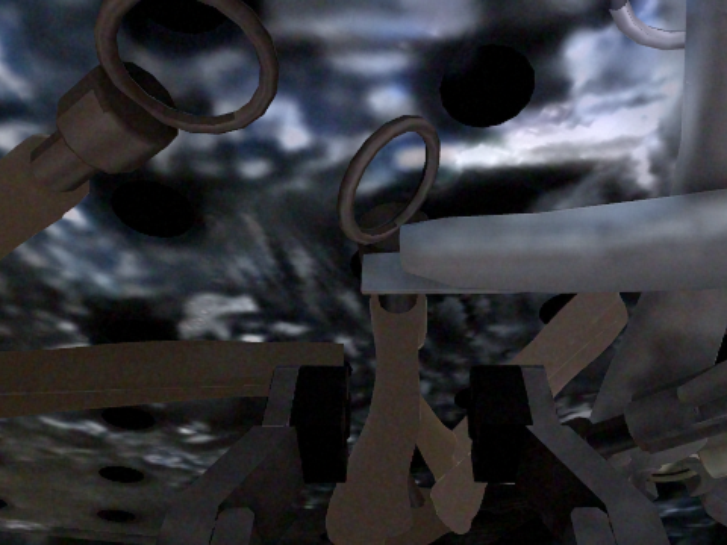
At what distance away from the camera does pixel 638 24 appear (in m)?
0.09

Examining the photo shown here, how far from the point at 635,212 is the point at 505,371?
4.0cm

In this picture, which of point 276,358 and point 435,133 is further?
point 276,358

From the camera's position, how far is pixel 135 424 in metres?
0.33

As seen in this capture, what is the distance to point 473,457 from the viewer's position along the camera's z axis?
0.12 meters

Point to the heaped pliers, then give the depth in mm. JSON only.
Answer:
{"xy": [645, 34], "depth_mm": 87}

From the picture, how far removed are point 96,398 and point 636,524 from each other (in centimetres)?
12.8

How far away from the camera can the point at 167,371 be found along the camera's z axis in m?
0.15

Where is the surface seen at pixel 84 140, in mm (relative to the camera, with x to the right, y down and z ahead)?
(-41, -19, 90)

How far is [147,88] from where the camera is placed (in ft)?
0.31

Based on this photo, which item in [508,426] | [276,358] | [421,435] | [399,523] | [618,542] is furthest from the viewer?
[399,523]

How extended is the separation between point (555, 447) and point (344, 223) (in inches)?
2.08

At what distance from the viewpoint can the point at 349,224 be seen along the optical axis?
10.3 centimetres

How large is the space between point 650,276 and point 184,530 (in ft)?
0.27

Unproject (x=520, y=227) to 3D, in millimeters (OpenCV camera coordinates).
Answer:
(26, -7, 96)

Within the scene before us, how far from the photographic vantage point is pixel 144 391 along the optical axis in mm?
153

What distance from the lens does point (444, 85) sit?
162 mm

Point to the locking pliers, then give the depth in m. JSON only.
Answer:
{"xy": [126, 132], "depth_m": 0.088}
